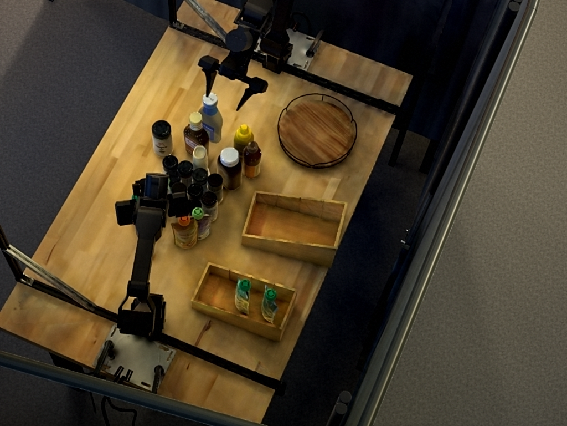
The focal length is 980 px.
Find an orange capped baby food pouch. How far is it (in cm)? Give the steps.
Location: (186, 236)
Endpoints: (173, 237), (198, 232)
Size in the image = √((198 - 173)² + (237 - 232)²) = 25 px
Actual size ≈ 6.8 cm
Distance = focal length · actual size / size in the image = 980 · 6.8 / 25 = 266.6 cm
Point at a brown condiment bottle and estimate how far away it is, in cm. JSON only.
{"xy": [248, 160], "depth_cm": 275.3}
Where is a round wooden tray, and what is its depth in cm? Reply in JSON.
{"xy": [323, 146], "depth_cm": 288.7}
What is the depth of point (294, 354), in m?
3.47
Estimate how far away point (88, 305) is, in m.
2.62
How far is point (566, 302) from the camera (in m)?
3.62
